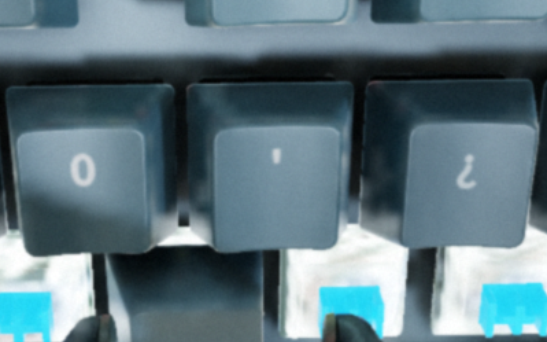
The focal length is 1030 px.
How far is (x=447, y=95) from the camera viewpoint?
108 millimetres

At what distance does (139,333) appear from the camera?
111mm

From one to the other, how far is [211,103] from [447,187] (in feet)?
0.084

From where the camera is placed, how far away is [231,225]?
10.6cm

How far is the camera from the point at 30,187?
10.2 cm

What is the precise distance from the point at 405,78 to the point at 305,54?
0.012m

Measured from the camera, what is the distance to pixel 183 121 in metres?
0.119

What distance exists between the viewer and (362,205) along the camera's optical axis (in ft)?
0.383

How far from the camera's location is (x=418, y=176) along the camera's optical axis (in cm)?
10.5

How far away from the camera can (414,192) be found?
0.105 m

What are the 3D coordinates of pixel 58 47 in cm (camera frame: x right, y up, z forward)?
(-2.4, 1.4, 11.4)

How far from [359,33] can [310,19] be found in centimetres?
2.0

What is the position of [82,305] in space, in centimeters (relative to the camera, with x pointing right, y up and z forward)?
(-2.3, -1.6, 12.5)

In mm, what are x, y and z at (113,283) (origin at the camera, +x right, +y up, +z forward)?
(-18, -13, 116)

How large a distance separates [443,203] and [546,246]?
0.024m

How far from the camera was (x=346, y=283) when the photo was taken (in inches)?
4.81
